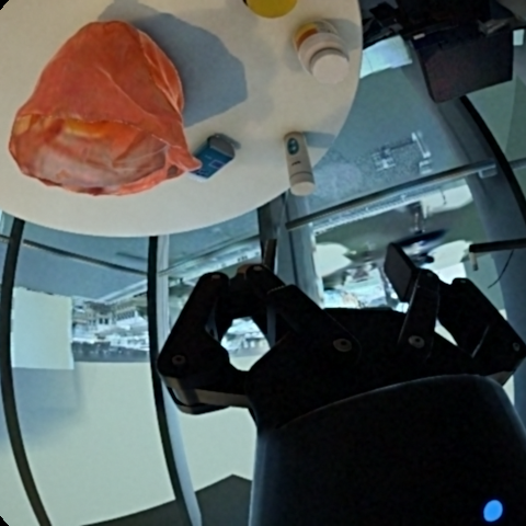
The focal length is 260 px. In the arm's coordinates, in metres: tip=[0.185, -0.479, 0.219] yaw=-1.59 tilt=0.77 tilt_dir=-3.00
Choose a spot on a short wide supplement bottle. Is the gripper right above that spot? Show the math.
Short wide supplement bottle: pixel (311, 32)
Spot straight below the gripper: (281, 41)
Offset right in the picture ≈ 0.029 m
Offset up in the picture ≈ 0.033 m
Picture right, in the arm's axes = (cos(yaw), sin(yaw)) = (cos(-1.59), sin(-1.59)) = (-0.019, -1.000)
Picture up, in the arm's axes = (-sin(yaw), cos(yaw)) = (1.000, -0.019)
Move = offset right · picture right + offset up · picture up = 0.029 · (-0.019, -1.000) + 0.033 · (1.000, -0.019) = (0.032, -0.030) m
Target = tip + move = (0.185, -0.479) + (0.032, -0.030) = (0.217, -0.509) m
Length of the move = √(0.032² + (-0.030)²) = 0.044 m
Lined up (within 0.02 m)? 0.044 ≥ 0.02, so no
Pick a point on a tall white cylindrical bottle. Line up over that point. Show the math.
Tall white cylindrical bottle: pixel (296, 141)
Spot straight below the gripper: (281, 41)
Offset right in the picture ≈ 0.023 m
Offset up in the picture ≈ -0.181 m
Picture right, in the arm's axes = (cos(yaw), sin(yaw)) = (cos(-1.59), sin(-1.59)) = (-0.019, -1.000)
Picture up, in the arm's axes = (-sin(yaw), cos(yaw)) = (1.000, -0.019)
Move = offset right · picture right + offset up · picture up = 0.023 · (-0.019, -1.000) + (-0.181) · (1.000, -0.019) = (-0.181, -0.020) m
Target = tip + move = (0.185, -0.479) + (-0.181, -0.020) = (0.004, -0.499) m
Length of the move = √((-0.181)² + (-0.020)²) = 0.182 m
Lined up before the move (within 0.02 m)? 0.182 ≥ 0.02, so no
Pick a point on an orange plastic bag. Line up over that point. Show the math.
Orange plastic bag: pixel (130, 110)
Spot straight below the gripper: (281, 41)
Offset right in the picture ≈ -0.156 m
Offset up in the picture ≈ 0.023 m (as if seen from straight overhead; perspective puts the point's pixel below the landing spot)
Picture right, in the arm's axes = (cos(yaw), sin(yaw)) = (cos(-1.59), sin(-1.59)) = (-0.019, -1.000)
Picture up, in the arm's axes = (-sin(yaw), cos(yaw)) = (1.000, -0.019)
Move = offset right · picture right + offset up · picture up = -0.156 · (-0.019, -1.000) + 0.023 · (1.000, -0.019) = (0.026, 0.156) m
Target = tip + move = (0.185, -0.479) + (0.026, 0.156) = (0.211, -0.323) m
Length of the move = √(0.026² + 0.156²) = 0.158 m
Lined up before the move (within 0.02 m)? 0.158 ≥ 0.02, so no
